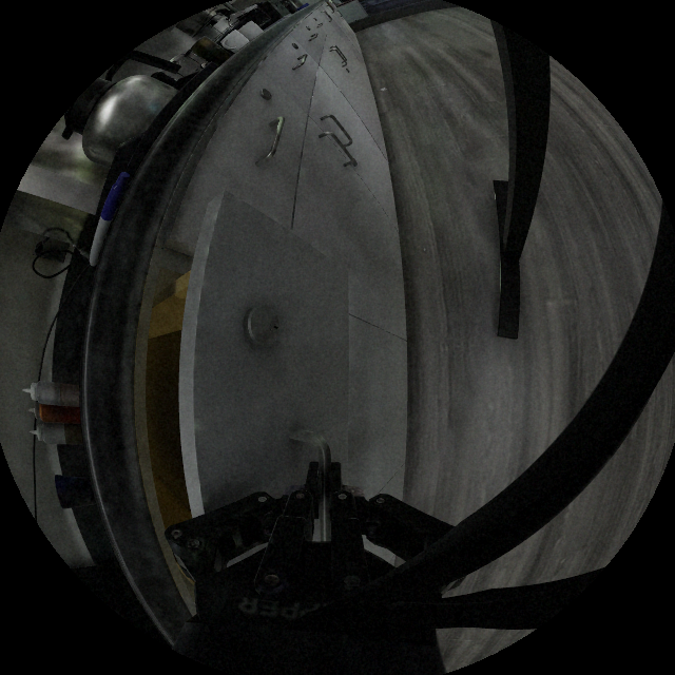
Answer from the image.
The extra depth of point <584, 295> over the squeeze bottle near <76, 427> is 20.6 centimeters.
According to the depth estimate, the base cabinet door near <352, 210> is 48.1 centimeters from the camera.
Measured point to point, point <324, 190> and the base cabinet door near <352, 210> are 11.4 centimeters apart.
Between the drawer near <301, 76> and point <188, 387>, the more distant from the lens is the drawer near <301, 76>.
